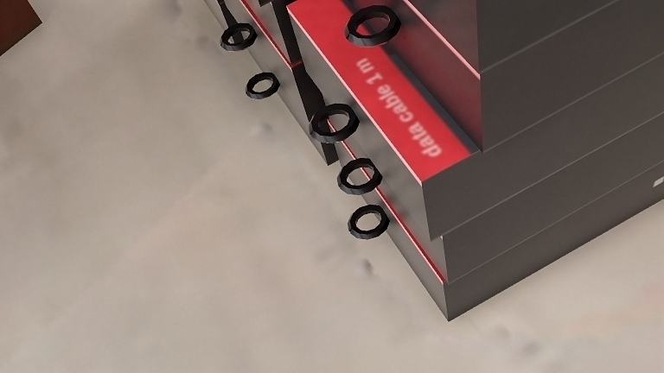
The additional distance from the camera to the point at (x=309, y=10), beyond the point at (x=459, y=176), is 0.035 m.
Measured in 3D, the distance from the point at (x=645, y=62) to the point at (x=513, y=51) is 0.048 m.
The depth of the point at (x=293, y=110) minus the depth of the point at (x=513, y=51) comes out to 0.144 m.
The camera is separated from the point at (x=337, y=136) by 0.205 m.
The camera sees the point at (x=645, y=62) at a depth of 0.186 m.
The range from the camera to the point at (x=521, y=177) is 0.199 m.
